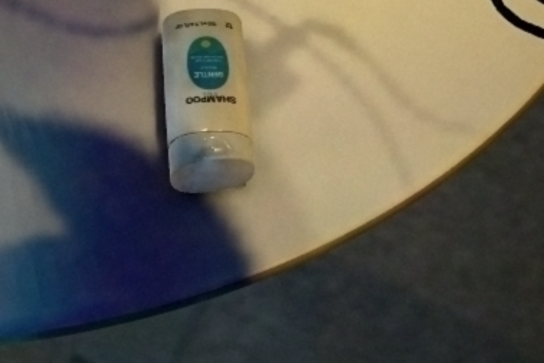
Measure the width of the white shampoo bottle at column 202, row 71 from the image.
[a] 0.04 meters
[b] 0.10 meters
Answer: [a] 0.04 meters
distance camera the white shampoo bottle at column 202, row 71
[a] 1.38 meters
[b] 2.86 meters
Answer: [a] 1.38 meters
